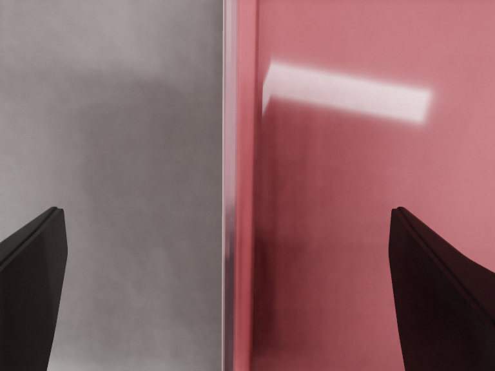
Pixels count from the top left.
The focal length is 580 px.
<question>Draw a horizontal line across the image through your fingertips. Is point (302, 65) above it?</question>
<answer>Yes.</answer>
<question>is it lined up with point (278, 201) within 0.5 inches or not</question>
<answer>no</answer>
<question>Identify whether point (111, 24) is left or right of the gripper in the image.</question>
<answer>Looks like left.</answer>
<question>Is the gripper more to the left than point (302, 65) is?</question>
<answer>yes</answer>
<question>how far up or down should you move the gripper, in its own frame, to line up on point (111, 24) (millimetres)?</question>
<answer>Move 42 millimetres up.</answer>
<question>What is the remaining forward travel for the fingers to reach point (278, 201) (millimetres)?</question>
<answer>Roughly 79 millimetres ahead of the tips.</answer>
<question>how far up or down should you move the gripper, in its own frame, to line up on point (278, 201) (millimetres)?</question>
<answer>Shift 21 millimetres down.</answer>
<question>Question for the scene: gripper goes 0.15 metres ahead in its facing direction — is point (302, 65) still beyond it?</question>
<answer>no</answer>
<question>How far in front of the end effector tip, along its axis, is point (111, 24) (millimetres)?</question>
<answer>83 millimetres more.</answer>
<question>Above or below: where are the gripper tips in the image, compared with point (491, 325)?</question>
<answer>In the image, the gripper tips are above point (491, 325).</answer>
